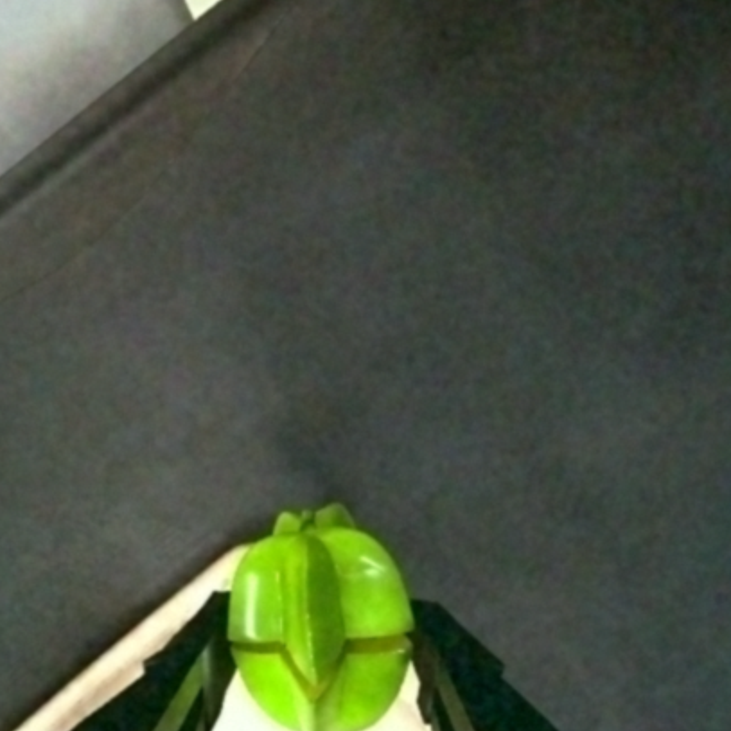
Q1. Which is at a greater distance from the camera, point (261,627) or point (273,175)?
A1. point (273,175)

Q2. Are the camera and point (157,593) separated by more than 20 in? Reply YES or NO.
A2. NO

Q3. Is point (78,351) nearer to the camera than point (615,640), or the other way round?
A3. point (78,351)

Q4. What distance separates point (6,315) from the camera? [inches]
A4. 7.7

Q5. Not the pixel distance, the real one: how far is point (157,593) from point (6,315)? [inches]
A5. 4.8

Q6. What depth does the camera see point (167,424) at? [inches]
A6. 8.2

